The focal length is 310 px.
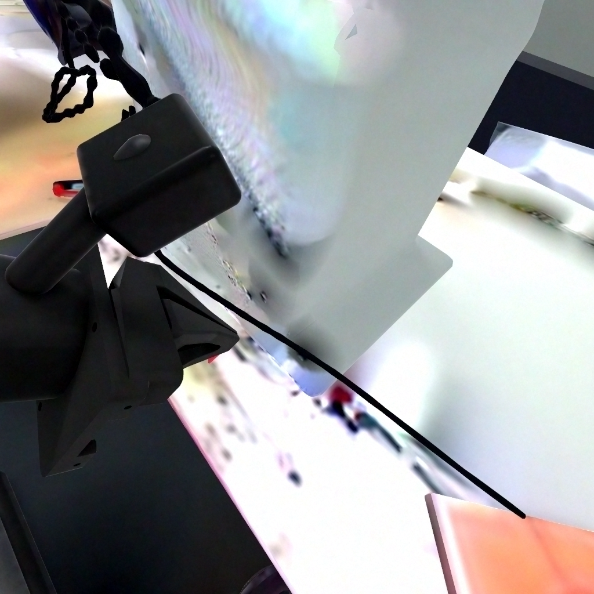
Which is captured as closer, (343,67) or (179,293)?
(343,67)

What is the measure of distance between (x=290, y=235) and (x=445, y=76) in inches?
3.96

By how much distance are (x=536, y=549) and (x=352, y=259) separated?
7.64 inches

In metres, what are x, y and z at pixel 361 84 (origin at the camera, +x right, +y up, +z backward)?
(0.023, 0.074, -0.107)

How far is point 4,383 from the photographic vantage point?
0.104 meters

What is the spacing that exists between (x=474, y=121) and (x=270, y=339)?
212 millimetres

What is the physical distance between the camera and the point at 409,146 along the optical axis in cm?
16.5

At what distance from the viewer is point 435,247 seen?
329 mm

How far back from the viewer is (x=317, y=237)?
15.7 cm

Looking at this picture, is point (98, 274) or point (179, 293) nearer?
point (98, 274)

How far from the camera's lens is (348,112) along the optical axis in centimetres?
11.3

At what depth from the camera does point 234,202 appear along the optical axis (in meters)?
0.102

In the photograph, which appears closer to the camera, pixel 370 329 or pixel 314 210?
pixel 314 210

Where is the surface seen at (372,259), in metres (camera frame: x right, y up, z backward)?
(0.061, 0.031, -0.250)

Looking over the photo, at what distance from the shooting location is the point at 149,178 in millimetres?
86

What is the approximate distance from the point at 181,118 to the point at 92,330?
0.272 ft

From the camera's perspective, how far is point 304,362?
0.710ft
